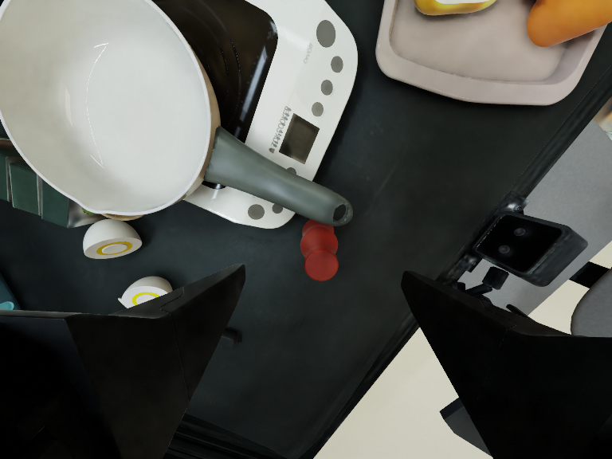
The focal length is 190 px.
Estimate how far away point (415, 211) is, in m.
0.18
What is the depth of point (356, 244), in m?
0.19
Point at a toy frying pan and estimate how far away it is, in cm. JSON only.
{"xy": [135, 145], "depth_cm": 13.7}
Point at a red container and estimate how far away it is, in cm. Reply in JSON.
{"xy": [321, 244], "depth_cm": 12.8}
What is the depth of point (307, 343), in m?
0.23
